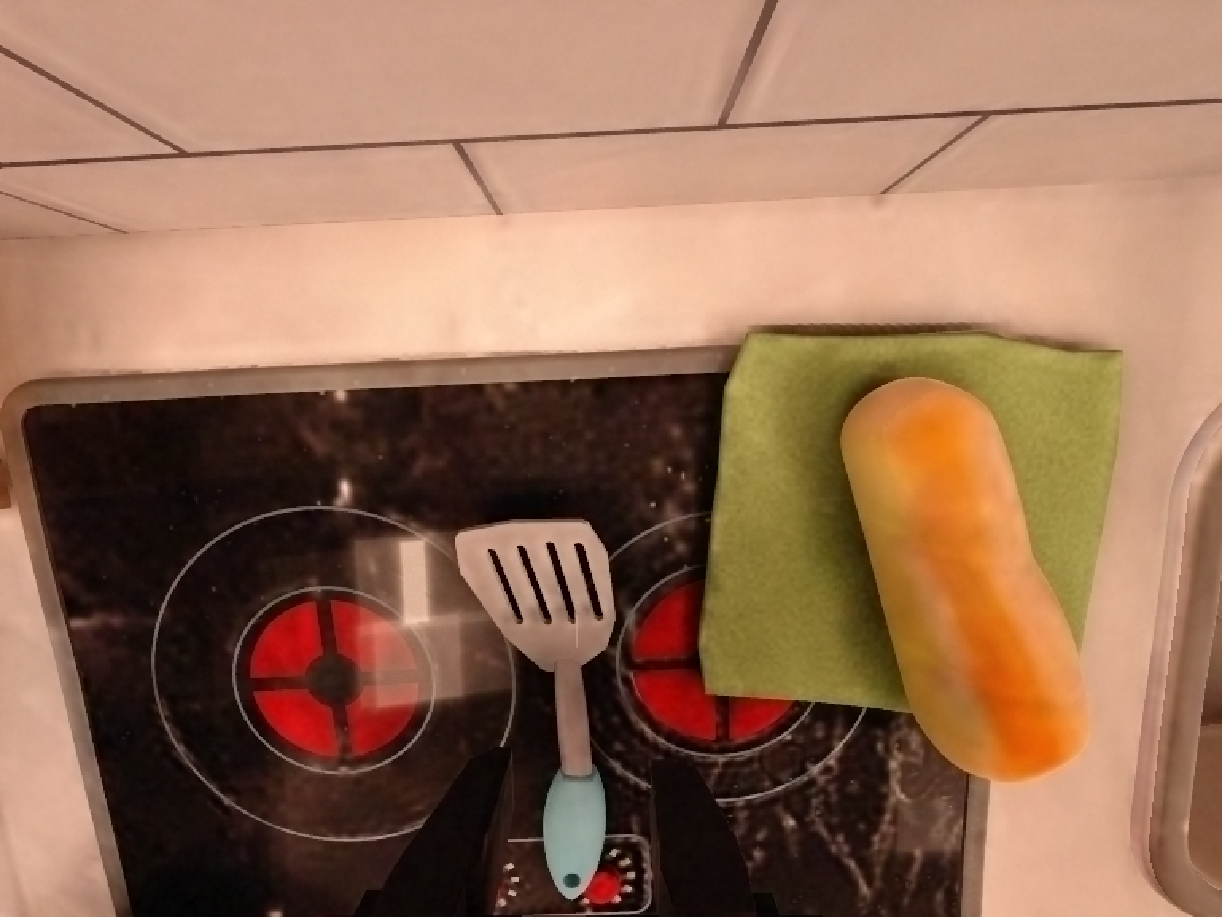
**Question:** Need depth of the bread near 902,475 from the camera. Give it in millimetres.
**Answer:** 96 millimetres

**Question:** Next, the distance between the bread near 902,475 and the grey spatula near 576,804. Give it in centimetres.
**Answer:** 12.5 centimetres

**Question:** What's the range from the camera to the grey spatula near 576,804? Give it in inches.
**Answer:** 5.2 inches

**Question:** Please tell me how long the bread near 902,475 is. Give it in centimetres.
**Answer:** 9.6 centimetres

